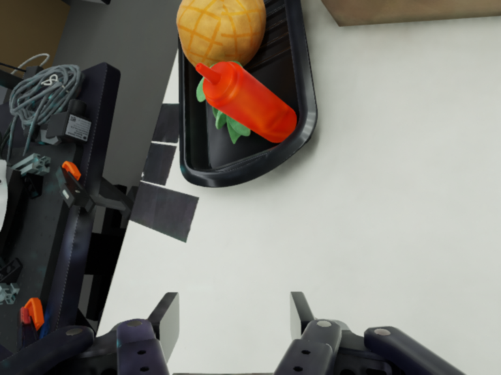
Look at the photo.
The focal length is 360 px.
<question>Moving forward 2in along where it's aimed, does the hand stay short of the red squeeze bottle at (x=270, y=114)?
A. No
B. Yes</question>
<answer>B</answer>
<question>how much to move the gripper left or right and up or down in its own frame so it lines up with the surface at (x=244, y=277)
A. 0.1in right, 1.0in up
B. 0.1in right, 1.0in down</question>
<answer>B</answer>
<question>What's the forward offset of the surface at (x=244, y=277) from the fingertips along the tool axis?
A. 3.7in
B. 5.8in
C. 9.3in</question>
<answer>B</answer>
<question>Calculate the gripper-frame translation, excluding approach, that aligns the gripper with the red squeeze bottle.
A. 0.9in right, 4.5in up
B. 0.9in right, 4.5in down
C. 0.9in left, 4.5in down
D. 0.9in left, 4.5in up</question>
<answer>A</answer>
